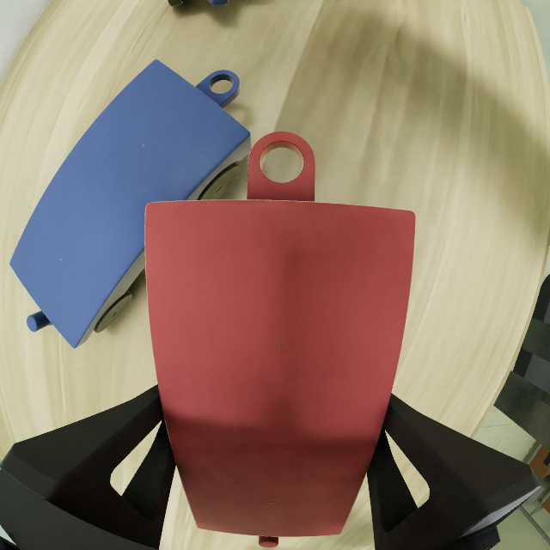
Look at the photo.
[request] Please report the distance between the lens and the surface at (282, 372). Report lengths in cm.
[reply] 7.0
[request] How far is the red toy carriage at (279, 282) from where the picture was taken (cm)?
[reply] 6.6
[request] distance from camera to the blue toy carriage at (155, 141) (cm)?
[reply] 10.5
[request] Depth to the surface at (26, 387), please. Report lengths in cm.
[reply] 16.7
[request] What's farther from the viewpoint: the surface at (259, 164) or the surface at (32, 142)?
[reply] surface at (32, 142)
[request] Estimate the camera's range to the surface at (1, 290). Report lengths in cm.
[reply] 15.2
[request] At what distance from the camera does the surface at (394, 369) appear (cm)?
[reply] 7.0
